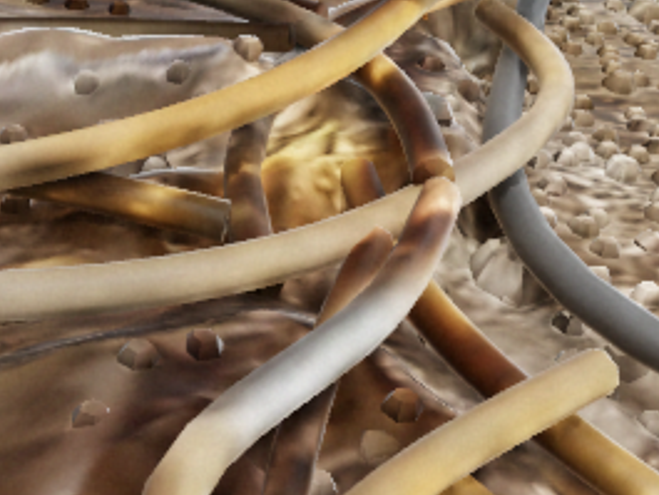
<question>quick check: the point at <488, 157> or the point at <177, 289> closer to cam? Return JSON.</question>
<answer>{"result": "point at <177, 289>"}</answer>
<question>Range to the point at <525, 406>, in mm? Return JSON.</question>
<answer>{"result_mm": 193}</answer>
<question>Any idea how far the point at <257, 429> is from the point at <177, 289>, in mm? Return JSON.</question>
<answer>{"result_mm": 37}</answer>
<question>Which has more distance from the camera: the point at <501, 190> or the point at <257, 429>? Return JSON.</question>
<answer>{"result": "point at <501, 190>"}</answer>
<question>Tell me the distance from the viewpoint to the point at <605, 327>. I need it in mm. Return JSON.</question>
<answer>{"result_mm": 229}</answer>
